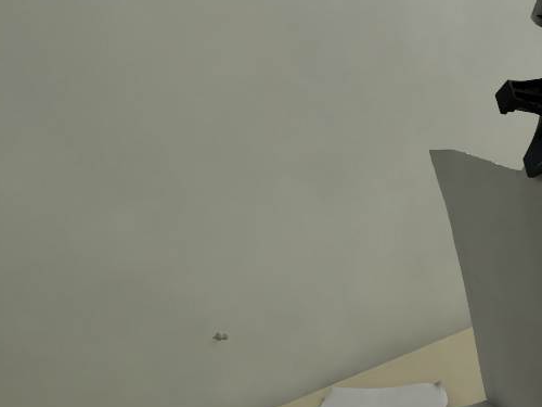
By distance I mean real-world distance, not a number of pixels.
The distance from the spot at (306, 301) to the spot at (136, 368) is 0.235 metres.
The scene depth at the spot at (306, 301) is 1.270 metres.
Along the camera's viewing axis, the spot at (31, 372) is 1.146 metres out.
